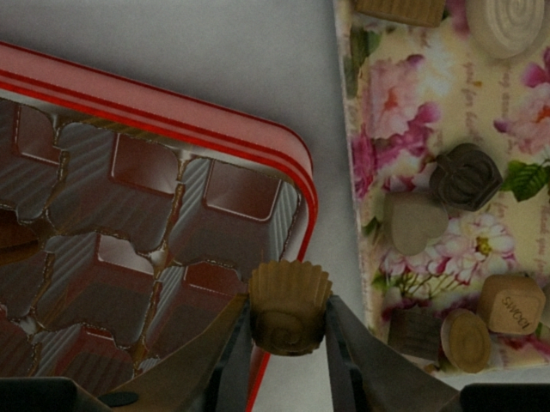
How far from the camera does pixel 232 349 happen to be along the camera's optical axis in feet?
0.328

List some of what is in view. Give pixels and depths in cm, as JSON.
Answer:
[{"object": "caramel fluted cup chocolate", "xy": [300, 309], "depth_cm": 12.9}, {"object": "small oval caramel chocolate", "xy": [469, 342], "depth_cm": 21.6}, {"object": "dark ribbed chocolate", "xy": [420, 340], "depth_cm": 21.8}, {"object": "beige heart chocolate", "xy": [406, 214], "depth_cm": 20.4}, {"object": "dark crown chocolate", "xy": [459, 175], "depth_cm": 19.9}]

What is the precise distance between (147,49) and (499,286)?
18.7cm

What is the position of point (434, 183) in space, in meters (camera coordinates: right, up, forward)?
(0.068, 0.010, 0.207)

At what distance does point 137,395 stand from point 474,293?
0.648 feet

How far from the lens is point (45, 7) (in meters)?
0.198

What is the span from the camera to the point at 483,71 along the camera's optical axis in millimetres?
196

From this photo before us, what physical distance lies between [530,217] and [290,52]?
130 millimetres

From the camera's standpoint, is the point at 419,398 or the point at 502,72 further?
the point at 502,72

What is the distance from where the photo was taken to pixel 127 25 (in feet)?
0.654

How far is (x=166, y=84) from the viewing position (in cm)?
20.7

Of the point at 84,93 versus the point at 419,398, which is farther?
the point at 84,93

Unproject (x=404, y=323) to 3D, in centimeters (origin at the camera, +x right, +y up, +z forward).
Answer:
(5.9, -5.4, 22.0)

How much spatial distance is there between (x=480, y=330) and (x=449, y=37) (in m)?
0.128

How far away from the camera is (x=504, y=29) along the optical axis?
0.582 feet

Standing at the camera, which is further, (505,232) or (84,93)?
(505,232)

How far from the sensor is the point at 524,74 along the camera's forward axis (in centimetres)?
19.6

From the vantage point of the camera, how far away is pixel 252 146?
16.3cm
